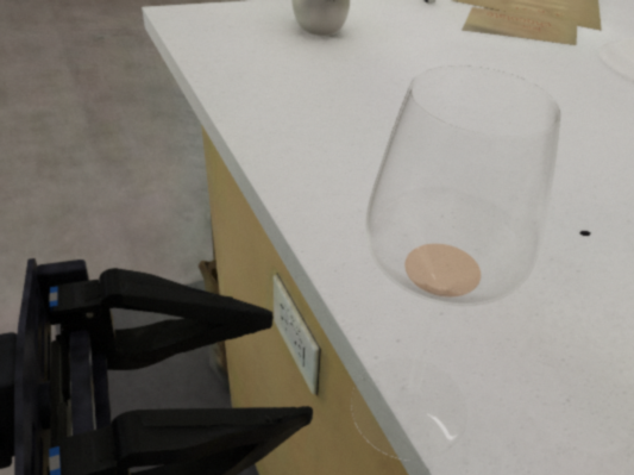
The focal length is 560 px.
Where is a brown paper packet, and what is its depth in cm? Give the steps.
Position in the image: (558, 27)
Edge pixels: (467, 18), (576, 33)
Size in the image = √((576 − 467)² + (33 − 18)²) = 110 px
Actual size ≈ 19.3 cm
Distance = focal length × actual size / size in the image = 560 × 19.3 / 110 = 98.3 cm
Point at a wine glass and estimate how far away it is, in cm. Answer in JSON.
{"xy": [462, 168], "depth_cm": 21.6}
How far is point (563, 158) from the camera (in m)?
0.652
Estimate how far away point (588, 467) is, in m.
0.357
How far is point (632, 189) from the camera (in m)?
0.617
